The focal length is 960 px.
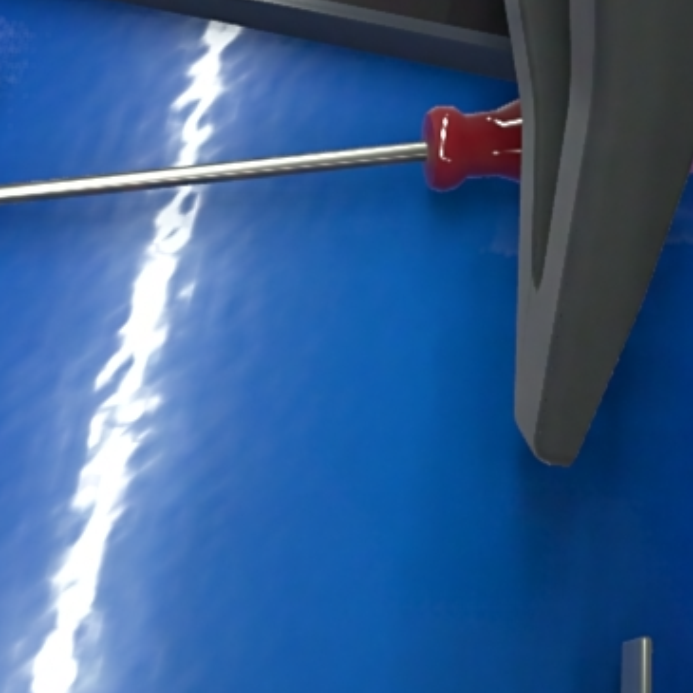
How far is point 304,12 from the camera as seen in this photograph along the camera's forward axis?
0.150 meters

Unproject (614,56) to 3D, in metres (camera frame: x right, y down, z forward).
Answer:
(0.018, -0.019, 0.070)

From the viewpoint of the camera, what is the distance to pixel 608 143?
73 millimetres

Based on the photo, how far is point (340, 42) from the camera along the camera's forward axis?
15.4 centimetres

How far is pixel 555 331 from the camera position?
0.082 meters

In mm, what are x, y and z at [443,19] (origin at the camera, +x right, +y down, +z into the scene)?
(14, -47, 151)

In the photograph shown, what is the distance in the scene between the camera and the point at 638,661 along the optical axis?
0.108m

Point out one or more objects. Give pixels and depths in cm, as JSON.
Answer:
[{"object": "red handled screwdriver", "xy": [486, 152], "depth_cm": 13.7}]

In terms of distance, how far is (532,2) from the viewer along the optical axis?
0.100 meters

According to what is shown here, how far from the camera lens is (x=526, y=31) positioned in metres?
0.100

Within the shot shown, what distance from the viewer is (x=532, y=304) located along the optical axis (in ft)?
0.309
